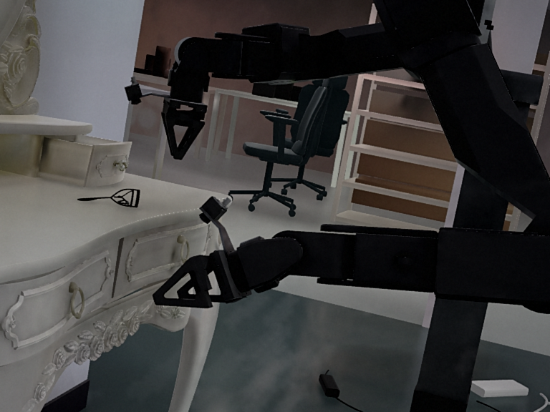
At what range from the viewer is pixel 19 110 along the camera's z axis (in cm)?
178.2

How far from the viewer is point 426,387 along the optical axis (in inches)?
51.62

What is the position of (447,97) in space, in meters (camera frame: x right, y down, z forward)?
(0.212, -0.133, 1.074)

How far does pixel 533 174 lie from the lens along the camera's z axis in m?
1.04

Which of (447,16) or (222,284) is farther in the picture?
(222,284)

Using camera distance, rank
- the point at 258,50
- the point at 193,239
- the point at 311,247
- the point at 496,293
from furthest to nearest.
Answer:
the point at 193,239 → the point at 258,50 → the point at 311,247 → the point at 496,293

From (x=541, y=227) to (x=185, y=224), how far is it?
757mm

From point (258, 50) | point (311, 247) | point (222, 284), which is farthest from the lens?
point (258, 50)

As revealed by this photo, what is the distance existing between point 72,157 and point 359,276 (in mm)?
759

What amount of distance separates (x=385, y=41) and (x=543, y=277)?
66.5 cm

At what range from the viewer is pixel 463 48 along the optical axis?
107.3 cm

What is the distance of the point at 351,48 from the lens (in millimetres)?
1596

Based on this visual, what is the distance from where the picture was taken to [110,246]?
1379mm

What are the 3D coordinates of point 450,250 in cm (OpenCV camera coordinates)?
(20.8, 5.3, 103.8)

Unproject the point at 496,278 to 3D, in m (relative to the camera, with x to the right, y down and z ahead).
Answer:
(0.259, 0.085, 1.023)

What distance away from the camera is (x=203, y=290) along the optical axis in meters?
1.09

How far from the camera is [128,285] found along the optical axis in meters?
1.48

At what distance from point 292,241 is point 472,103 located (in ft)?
0.92

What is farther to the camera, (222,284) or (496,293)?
(222,284)

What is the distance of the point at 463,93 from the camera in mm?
1069

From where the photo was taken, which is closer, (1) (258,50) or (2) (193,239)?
(1) (258,50)

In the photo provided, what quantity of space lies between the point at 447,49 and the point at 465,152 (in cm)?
13.0

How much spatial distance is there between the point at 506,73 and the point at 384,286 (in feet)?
1.21
